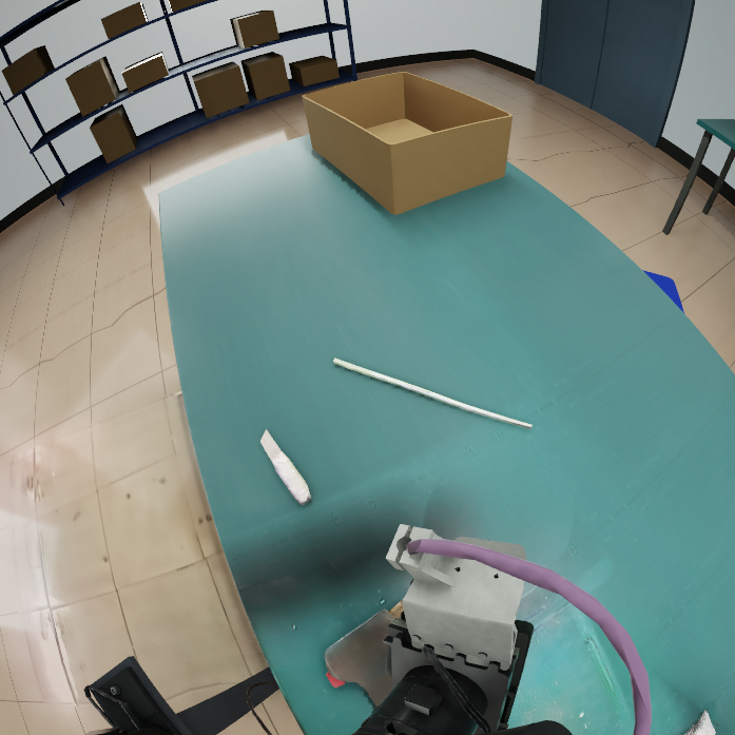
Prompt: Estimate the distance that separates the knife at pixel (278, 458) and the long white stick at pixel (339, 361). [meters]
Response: 0.152

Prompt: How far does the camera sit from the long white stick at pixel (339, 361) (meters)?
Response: 0.517

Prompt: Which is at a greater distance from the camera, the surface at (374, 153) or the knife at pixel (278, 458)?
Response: surface at (374, 153)

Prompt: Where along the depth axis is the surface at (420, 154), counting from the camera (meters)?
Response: 0.601

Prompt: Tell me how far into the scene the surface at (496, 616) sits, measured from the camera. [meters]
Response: 0.145

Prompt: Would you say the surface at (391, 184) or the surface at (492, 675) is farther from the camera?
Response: surface at (391, 184)

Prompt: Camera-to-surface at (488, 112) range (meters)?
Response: 0.668

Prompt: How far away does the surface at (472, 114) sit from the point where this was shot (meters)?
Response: 0.711

